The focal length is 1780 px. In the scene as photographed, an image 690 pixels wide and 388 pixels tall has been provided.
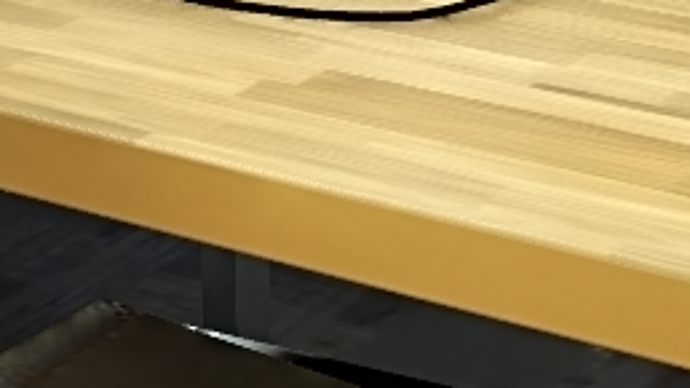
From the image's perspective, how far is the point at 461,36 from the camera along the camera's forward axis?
883 millimetres

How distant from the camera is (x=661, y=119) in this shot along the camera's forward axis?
30.74 inches

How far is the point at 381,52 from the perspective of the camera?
85.9 centimetres

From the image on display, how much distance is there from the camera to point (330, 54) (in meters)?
0.854

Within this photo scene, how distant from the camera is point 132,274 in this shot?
2.322 m

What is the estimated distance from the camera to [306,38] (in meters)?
0.875

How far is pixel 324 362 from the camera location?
154.0 cm

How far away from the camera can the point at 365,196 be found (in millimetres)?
699

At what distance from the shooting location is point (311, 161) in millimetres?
731
